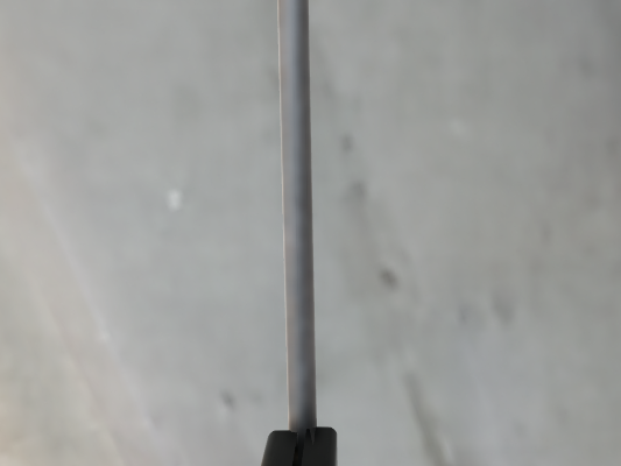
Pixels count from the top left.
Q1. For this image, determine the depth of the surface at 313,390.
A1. 0.156 m

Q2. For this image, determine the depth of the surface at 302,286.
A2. 0.151 m

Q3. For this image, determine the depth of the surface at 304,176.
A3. 0.148 m

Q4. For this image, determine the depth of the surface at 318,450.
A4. 0.146 m

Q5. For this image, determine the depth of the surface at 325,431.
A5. 0.154 m

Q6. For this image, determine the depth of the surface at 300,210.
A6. 0.149 m

